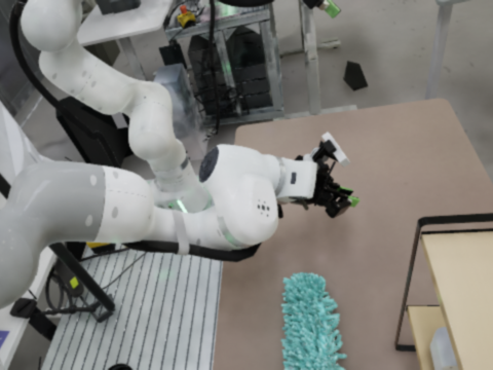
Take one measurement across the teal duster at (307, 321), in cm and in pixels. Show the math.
Real size: about 9.5 cm
Edge pixels: (284, 321), (338, 321)
Size in the image = 338 - 284 = 54 px
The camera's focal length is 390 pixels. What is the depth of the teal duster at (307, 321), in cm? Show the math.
Distance = focal length * real size / size in the image = 390 * 9.5 / 54 = 68.6 cm
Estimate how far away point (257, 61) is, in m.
2.327
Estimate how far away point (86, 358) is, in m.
0.976
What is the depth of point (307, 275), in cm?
75.4
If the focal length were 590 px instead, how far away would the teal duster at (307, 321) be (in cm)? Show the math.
Distance = focal length * real size / size in the image = 590 * 9.5 / 54 = 103.8 cm
